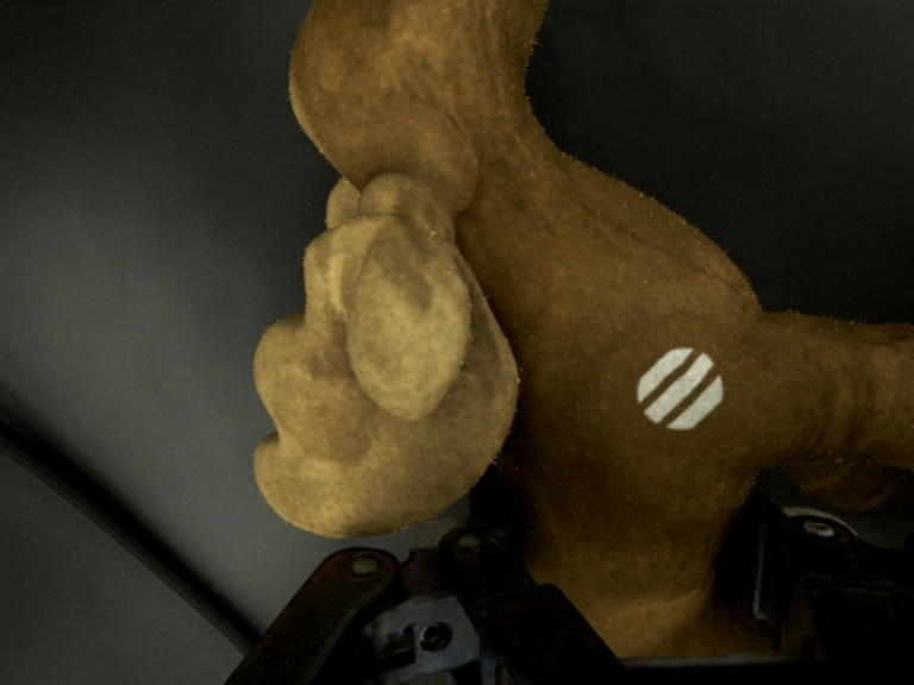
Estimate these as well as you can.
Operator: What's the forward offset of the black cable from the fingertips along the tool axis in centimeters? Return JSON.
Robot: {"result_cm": 3.0}
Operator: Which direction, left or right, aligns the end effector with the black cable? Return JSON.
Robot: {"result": "left"}
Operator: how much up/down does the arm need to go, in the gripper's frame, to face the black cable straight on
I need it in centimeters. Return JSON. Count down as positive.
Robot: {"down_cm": 3.6}
